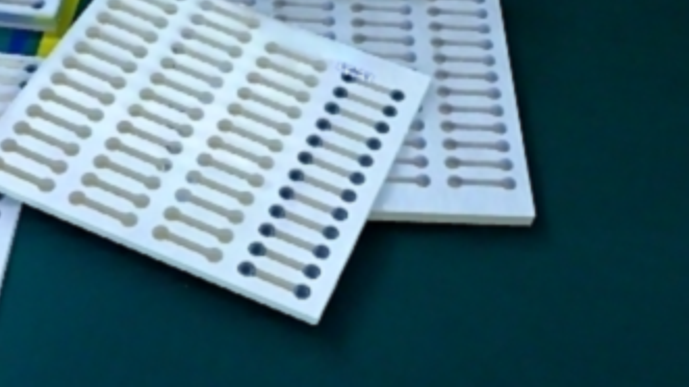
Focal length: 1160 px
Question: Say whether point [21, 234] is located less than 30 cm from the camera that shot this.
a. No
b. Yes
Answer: a

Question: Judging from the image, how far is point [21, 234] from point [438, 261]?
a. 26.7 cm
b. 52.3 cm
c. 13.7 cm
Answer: a

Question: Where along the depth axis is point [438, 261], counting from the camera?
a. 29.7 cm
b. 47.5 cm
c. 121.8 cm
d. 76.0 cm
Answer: d

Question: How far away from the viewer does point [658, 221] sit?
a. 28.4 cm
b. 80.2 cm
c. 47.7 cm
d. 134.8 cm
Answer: b

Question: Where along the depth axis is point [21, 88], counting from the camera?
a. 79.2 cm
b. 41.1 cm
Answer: a

